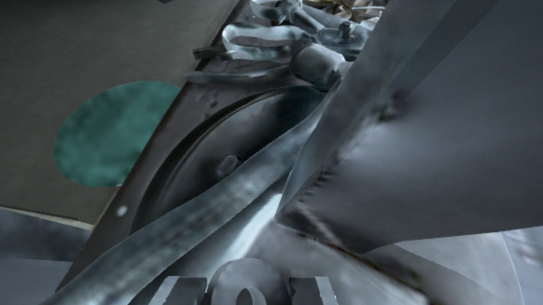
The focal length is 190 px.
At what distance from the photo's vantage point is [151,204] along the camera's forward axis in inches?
4.77

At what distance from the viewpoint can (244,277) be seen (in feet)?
0.238

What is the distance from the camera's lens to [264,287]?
71mm

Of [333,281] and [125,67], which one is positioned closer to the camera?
[333,281]

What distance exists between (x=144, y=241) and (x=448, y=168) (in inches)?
4.04

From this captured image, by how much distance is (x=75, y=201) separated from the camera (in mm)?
844

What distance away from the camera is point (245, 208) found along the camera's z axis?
110 millimetres

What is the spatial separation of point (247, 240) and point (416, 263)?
0.080 meters

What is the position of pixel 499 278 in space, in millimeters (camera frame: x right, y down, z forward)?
(98, 54, 85)

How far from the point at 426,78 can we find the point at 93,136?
688 millimetres

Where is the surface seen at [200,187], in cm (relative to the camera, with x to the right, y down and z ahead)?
(-4.6, 2.2, 12.2)

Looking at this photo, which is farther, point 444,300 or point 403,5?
point 444,300

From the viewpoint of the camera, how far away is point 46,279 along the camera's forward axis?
42.8 cm

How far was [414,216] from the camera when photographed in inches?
2.08

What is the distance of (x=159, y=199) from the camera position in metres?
0.121

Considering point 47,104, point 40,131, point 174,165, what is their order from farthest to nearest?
point 47,104
point 40,131
point 174,165

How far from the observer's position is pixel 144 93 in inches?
23.24

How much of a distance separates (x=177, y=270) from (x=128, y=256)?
27 millimetres

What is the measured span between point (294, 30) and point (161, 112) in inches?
19.35

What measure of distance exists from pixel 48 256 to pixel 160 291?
1.965 feet

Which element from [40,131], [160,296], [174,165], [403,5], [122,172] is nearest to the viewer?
[403,5]

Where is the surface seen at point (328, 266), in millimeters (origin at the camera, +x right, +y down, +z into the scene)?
(26, 53, 91)

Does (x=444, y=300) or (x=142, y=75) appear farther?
(x=142, y=75)
